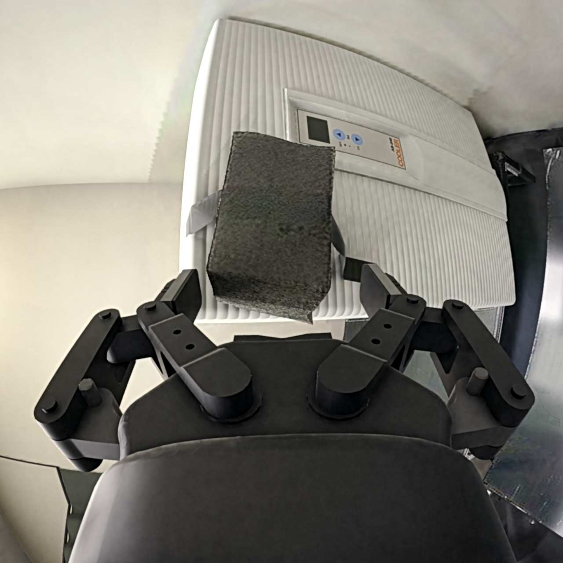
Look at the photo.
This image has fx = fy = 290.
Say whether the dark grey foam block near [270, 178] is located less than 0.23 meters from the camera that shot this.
Yes.
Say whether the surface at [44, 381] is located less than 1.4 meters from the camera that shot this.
Yes.
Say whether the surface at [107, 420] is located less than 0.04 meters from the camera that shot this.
No.
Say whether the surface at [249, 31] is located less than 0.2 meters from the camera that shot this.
No.
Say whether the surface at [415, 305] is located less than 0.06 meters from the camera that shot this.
No.
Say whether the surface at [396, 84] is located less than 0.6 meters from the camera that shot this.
Yes.
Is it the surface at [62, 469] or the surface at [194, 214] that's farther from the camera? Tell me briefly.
That would be the surface at [62, 469].
